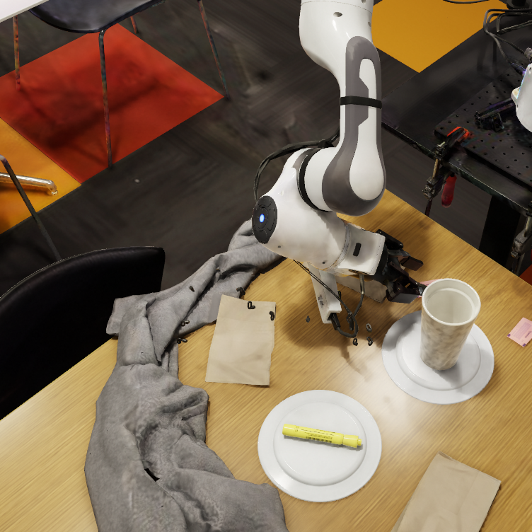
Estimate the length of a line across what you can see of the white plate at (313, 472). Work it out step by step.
Physical span: about 18.9 cm
Edges: (257, 446), (381, 446)
Span in the image = 381 - 257 = 124 px
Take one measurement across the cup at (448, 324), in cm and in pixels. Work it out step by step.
Physical span: about 8.2 cm
Edges: (421, 323), (472, 325)
Span in the image = sqrt((472 - 421)^2 + (325 - 323)^2) = 51 px
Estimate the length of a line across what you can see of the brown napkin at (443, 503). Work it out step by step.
Physical span: about 10.8 cm
Edges: (415, 489), (483, 523)
Span in the image = sqrt((483 - 415)^2 + (523 - 489)^2) = 76 px
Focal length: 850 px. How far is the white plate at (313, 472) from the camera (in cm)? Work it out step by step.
Distance from the camera = focal length * physical span / span in the image = 850 * 18.9 / 124 = 129.6 cm
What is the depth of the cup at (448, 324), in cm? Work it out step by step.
Distance from the camera = focal length * physical span / span in the image = 850 * 8.2 / 51 = 136.7 cm
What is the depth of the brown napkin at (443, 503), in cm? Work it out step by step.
Distance from the camera = focal length * physical span / span in the image = 850 * 10.8 / 76 = 120.8 cm
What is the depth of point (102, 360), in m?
1.368
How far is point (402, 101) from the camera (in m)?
1.675
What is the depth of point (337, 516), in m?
1.225
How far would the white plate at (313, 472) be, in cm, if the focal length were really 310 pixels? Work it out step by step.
Distance from the camera = focal length * physical span / span in the image = 310 * 18.9 / 124 = 47.2 cm
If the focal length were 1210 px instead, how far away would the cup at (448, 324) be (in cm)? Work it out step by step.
Distance from the camera = focal length * physical span / span in the image = 1210 * 8.2 / 51 = 194.5 cm
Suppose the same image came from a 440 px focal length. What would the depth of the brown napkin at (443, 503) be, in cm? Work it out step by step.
Distance from the camera = focal length * physical span / span in the image = 440 * 10.8 / 76 = 62.5 cm
